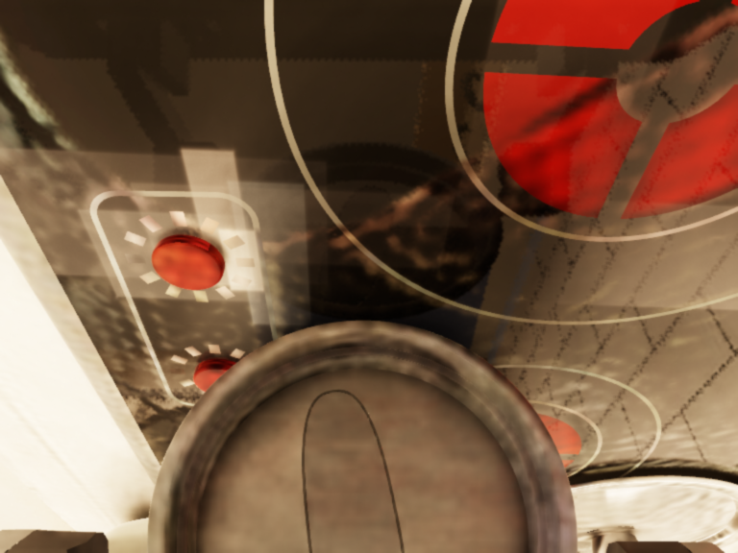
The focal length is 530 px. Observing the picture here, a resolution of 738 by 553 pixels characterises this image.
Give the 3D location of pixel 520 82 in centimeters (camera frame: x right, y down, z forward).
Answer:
(2.0, -2.6, 7.0)

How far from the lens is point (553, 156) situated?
0.256ft

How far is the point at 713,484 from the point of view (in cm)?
15.6

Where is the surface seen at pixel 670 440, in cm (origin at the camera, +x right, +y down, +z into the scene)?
(8.2, 4.5, 14.3)

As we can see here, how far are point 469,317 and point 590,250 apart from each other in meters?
0.026

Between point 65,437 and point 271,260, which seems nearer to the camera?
point 271,260

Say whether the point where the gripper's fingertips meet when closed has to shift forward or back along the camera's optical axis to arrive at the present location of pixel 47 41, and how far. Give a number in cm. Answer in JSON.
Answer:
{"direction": "back", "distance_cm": 1.7}

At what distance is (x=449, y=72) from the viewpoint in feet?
0.225

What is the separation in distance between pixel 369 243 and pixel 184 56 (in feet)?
0.132

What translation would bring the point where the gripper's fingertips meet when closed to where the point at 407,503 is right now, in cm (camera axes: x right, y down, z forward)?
(0.9, -0.8, 0.7)

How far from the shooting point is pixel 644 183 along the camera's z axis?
0.081 m

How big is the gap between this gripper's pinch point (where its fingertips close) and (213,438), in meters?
0.033

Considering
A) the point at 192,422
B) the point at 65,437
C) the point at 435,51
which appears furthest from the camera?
the point at 65,437

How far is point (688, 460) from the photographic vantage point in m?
0.153

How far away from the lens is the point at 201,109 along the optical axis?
0.073 meters

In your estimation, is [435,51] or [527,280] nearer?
[435,51]

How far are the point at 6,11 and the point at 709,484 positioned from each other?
0.640ft

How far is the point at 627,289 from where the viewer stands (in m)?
0.099

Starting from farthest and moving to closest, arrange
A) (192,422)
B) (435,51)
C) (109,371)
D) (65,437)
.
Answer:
(65,437) → (109,371) → (192,422) → (435,51)

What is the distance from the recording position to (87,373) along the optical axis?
121 millimetres

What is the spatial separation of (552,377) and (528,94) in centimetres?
7.3

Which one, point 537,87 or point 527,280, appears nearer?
point 537,87

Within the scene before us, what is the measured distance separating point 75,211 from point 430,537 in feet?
0.260

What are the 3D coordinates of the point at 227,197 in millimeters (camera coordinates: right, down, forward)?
(-23, -13, 84)

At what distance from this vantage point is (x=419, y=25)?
0.212 ft

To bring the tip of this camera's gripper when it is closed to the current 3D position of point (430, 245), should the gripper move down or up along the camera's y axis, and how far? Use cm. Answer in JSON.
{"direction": "up", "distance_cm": 5.3}

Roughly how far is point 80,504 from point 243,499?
138mm
